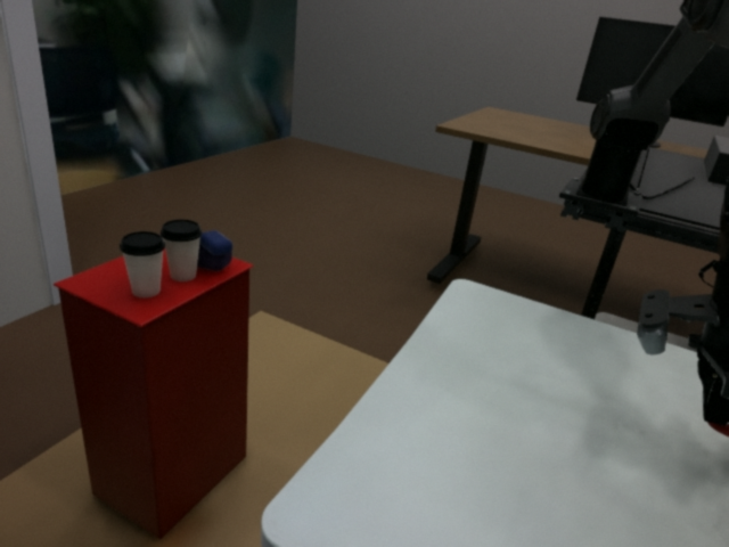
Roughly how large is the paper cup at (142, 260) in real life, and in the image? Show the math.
Actual span ≈ 13.2 cm
Opposite edges: (142, 231), (142, 297)
Span in the image = 297 - 231 = 66 px
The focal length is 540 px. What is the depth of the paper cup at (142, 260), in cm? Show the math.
Depth = focal length * actual span / span in the image = 540 * 13.2 / 66 = 108.0 cm
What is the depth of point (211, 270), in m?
1.219
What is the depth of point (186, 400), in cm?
120.5
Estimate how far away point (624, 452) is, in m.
0.608
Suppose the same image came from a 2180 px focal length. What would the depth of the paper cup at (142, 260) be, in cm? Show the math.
Depth = focal length * actual span / span in the image = 2180 * 13.2 / 66 = 436.0 cm
